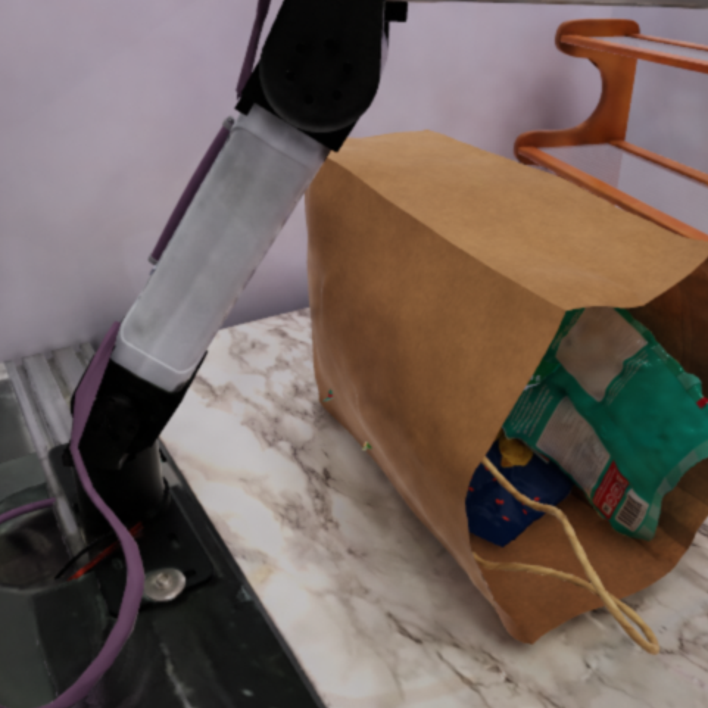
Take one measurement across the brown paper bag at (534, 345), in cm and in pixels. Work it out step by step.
True size ≈ 36.4 cm
Edges: (352, 137), (696, 531)
Size in the image = √((696 - 352)² + (531 - 137)²) = 523 px
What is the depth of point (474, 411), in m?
0.398
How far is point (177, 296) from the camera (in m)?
0.470
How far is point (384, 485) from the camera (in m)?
0.601
